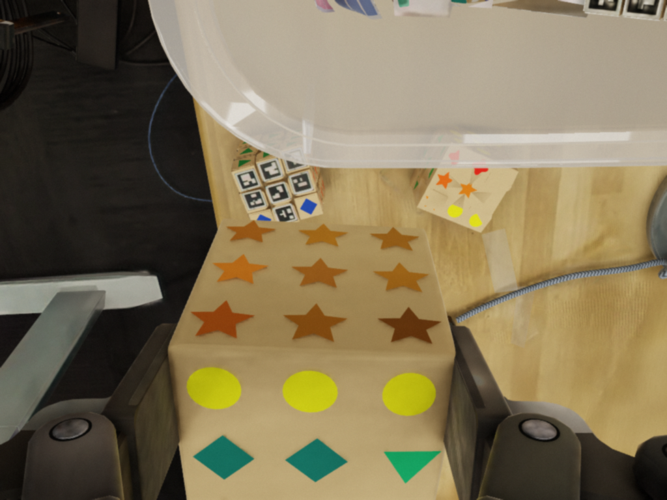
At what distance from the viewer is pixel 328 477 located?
130 mm

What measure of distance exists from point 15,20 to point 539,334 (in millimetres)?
564

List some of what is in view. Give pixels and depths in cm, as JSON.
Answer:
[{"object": "desk lamp", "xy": [653, 226], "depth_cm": 50.6}]

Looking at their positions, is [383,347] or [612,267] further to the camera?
[612,267]

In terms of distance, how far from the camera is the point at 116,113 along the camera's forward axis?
4.007ft

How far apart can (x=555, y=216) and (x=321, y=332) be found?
0.443 m

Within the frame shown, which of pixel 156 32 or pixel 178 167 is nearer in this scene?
pixel 156 32

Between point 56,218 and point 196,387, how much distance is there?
1356mm

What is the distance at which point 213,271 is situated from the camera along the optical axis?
13.7cm

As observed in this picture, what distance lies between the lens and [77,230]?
135.1cm

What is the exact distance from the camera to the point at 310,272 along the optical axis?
0.138 m

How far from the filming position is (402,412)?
0.120 meters

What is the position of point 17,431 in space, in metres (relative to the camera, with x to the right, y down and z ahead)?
(-0.526, 0.302, 1.007)

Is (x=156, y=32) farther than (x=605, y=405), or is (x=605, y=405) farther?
(x=156, y=32)

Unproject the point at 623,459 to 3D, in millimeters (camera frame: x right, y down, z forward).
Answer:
(43, 31, 90)

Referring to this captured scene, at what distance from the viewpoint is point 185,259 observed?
1.384 metres

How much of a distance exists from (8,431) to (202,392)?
1054mm

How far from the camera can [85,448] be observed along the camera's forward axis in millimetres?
84
